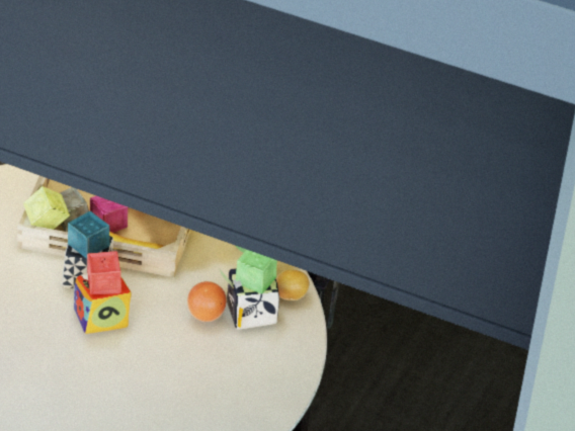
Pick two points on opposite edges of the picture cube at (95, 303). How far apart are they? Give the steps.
True size ~ 10.3 cm
Opposite edges: (74, 303), (129, 303)
Size in the image = 129 - 74 = 55 px
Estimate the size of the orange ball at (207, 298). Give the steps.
True size ~ 7.1 cm
Opposite edges: (207, 281), (207, 321)
Size in the image = 321 - 281 = 40 px
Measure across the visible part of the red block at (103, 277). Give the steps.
True size ~ 7.5 cm
Opposite edges: (102, 251), (105, 294)
Size in the image = sqrt((105 - 102)**2 + (294 - 251)**2) = 43 px
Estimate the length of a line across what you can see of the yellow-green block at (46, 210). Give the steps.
True size ~ 7.4 cm
Opposite edges: (33, 194), (59, 224)
Size in the image = sqrt((59 - 33)**2 + (224 - 194)**2) = 40 px
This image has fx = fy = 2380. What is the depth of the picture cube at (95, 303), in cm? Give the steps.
Depth = focal length * true size / size in the image = 2380 * 10.3 / 55 = 445.7 cm
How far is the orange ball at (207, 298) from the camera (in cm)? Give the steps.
Depth = focal length * true size / size in the image = 2380 * 7.1 / 40 = 422.4 cm
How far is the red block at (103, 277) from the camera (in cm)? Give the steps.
Depth = focal length * true size / size in the image = 2380 * 7.5 / 43 = 415.1 cm
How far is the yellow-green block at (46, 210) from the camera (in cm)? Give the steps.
Depth = focal length * true size / size in the image = 2380 * 7.4 / 40 = 440.3 cm
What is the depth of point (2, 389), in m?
4.13
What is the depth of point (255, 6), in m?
2.61
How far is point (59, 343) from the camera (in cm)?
421.7
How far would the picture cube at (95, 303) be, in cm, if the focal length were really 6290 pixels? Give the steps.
Depth = focal length * true size / size in the image = 6290 * 10.3 / 55 = 1177.9 cm
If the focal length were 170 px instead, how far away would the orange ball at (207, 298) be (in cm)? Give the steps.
Depth = focal length * true size / size in the image = 170 * 7.1 / 40 = 30.2 cm
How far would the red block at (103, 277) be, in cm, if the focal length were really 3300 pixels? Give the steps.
Depth = focal length * true size / size in the image = 3300 * 7.5 / 43 = 575.6 cm
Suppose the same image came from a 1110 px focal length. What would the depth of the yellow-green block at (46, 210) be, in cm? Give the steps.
Depth = focal length * true size / size in the image = 1110 * 7.4 / 40 = 205.3 cm
